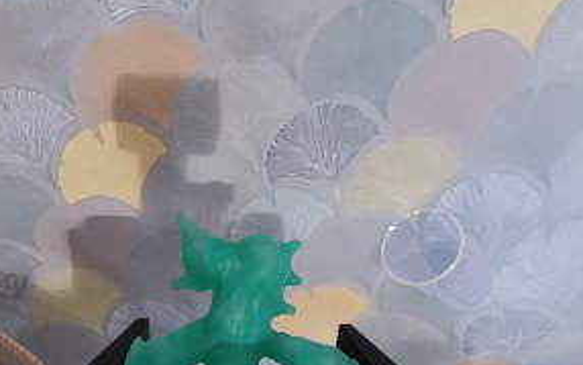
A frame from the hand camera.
I'd like the distance from the camera to the point at (7, 170). Give it in inches. Round it. Answer in JSON.
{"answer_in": 7}

The point at (270, 66) vs the clear plastic cup at (457, 288), which is nearer the lens? Answer in JSON.
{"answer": "point at (270, 66)"}

Distance from camera: which is greater, the point at (412, 333) or the point at (115, 184)? Answer in JSON.
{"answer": "point at (412, 333)"}

Find the depth of the point at (68, 17). Give it in inches. Round it. Answer in JSON.
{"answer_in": 6}

distance camera the point at (217, 147)
Give it in inches. Round it. Answer in JSON.
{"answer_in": 7}

Distance of the point at (351, 192) from the lens? Give it in inches. Round it. Answer in JSON.
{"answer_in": 8}

